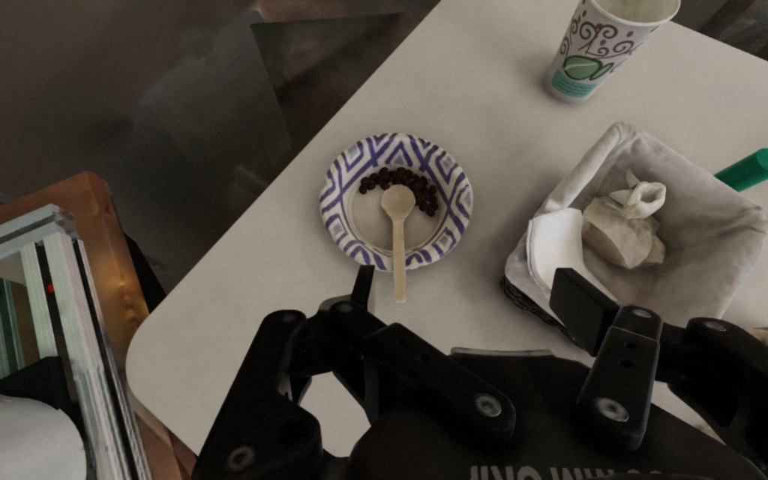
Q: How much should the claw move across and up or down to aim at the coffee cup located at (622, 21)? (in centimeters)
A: 17.3 cm right; 16.4 cm up
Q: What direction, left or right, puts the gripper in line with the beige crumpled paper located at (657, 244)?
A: right
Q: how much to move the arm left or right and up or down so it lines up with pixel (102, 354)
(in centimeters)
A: 31.5 cm left; 13.5 cm down
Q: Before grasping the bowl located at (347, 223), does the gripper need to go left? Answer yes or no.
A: yes
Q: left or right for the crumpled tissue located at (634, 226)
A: right
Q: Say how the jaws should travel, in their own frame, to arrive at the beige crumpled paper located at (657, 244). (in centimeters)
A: 21.7 cm right; 3.3 cm down; 14.4 cm forward
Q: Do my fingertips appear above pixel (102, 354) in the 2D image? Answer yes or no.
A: yes
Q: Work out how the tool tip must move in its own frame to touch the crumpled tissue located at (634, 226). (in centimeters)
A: 19.3 cm right; 1.7 cm down; 14.6 cm forward
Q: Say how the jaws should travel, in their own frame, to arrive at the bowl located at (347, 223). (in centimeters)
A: 8.2 cm left; 2.2 cm down; 16.2 cm forward
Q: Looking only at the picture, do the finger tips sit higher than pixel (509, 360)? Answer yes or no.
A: yes
